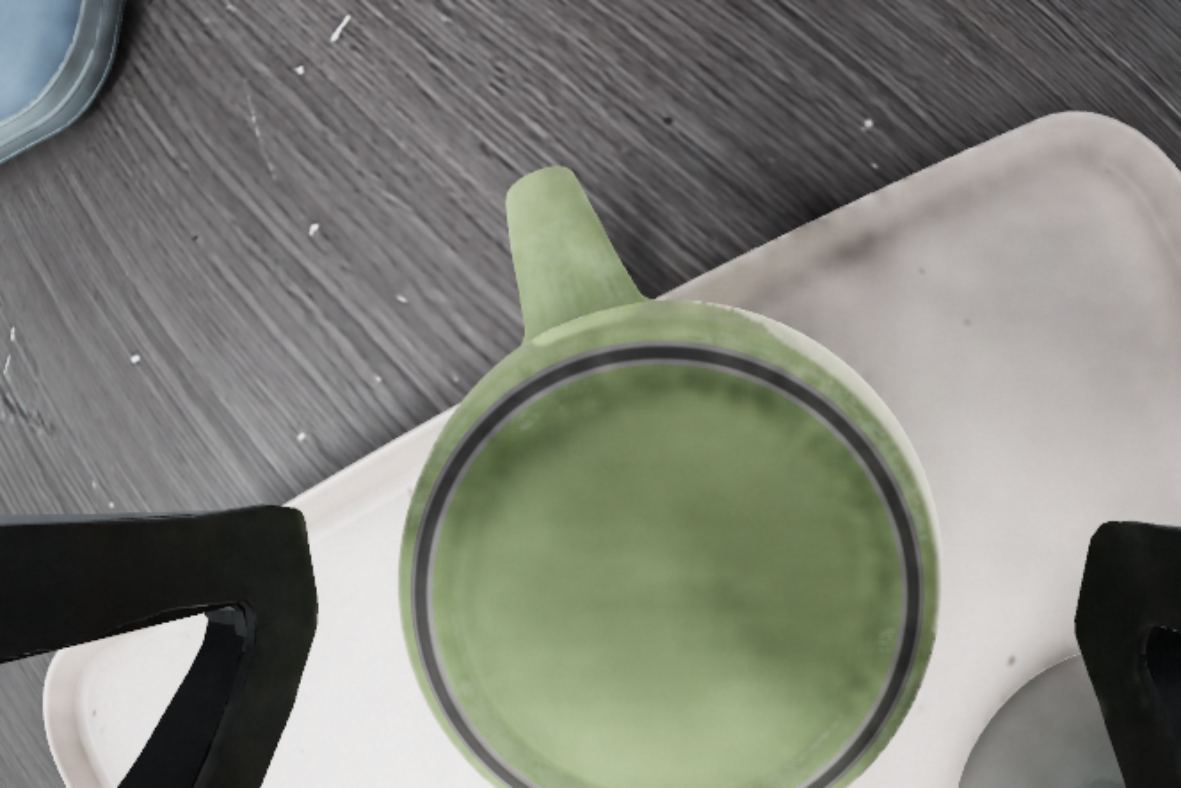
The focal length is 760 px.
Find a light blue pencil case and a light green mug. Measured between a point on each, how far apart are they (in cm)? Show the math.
Light blue pencil case: at (41, 75), depth ≈ 16.5 cm
Light green mug: at (723, 550), depth ≈ 7.8 cm
Offset across the image ≈ 25.3 cm
Depth offset = 16.5 - 7.8 = 8.7 cm
Distance = √(offset across the image² + depth offset²) = √(25.3² + 8.7²) = 26.8 cm
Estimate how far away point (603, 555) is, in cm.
7.8
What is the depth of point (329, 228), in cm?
19.2
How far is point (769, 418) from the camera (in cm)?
7.8
